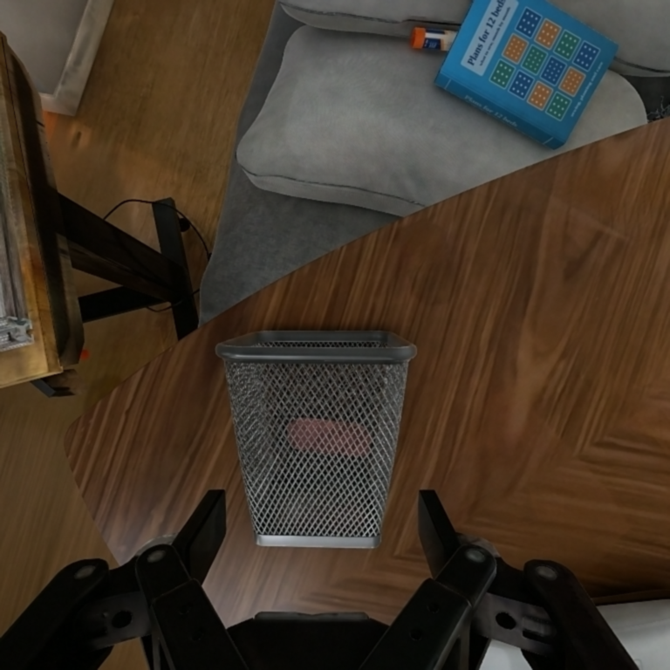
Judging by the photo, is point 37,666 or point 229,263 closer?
point 37,666

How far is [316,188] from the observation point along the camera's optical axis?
26.26 inches

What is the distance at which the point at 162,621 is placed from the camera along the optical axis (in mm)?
82

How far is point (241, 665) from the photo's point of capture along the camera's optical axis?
7.2 cm

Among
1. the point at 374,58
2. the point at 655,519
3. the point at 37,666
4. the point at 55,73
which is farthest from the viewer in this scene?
the point at 55,73

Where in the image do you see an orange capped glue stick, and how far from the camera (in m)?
[437, 42], 0.599 m

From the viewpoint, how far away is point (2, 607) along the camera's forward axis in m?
1.24

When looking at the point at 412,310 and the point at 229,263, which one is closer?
the point at 412,310

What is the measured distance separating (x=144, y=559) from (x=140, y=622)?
17 mm

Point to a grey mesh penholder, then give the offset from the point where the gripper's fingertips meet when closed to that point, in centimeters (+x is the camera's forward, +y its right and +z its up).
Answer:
(356, 523), offset (3.6, 1.9, -3.3)

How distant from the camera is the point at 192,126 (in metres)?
1.37

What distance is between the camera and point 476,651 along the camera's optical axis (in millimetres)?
101

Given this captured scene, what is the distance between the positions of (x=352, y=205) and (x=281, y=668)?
2.514ft

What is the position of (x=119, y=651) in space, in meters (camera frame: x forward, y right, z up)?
(1.197, -0.742, -1.087)

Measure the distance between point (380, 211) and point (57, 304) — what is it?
629 mm

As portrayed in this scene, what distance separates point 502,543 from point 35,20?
1.93 metres

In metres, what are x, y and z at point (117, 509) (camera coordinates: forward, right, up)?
(0.253, -0.158, -0.127)

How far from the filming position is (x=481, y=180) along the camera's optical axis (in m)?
0.60

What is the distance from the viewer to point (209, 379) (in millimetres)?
257
